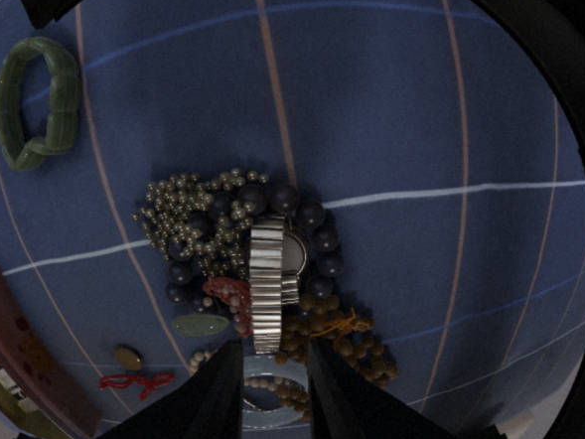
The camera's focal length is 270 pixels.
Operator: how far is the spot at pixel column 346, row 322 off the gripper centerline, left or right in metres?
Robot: 0.036 right
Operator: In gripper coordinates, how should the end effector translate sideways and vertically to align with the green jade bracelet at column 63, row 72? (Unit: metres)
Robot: 0.097 left, then 0.116 up
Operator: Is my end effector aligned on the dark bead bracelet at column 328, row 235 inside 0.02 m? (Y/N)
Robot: N
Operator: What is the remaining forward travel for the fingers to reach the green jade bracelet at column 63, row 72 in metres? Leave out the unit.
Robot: 0.034
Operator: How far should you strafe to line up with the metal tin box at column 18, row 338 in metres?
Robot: 0.211 left
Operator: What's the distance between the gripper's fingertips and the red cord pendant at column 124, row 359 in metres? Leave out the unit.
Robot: 0.138
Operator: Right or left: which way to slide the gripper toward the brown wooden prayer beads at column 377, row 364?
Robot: right
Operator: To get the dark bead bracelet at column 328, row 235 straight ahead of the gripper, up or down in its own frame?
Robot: up
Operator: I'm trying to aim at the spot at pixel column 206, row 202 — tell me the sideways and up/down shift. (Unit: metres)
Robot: 0.029 left, then 0.046 up
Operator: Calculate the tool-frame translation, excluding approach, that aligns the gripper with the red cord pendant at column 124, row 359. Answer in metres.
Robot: 0.110 left, then 0.066 down
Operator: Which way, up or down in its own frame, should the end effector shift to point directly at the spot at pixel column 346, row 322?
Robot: down
